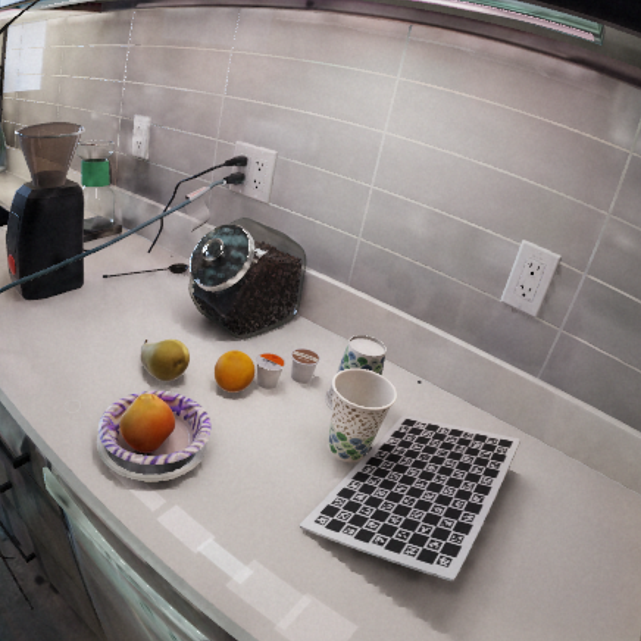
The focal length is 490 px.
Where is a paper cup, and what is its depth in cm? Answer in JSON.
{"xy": [356, 419], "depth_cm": 62.6}
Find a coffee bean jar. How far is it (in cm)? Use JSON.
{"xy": [272, 302], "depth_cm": 90.3}
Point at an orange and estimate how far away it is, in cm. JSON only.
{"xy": [237, 368], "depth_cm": 73.6}
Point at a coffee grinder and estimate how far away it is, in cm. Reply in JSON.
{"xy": [53, 231], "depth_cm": 81.9}
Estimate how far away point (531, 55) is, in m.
0.601
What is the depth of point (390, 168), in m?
0.808
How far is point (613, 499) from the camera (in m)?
0.701
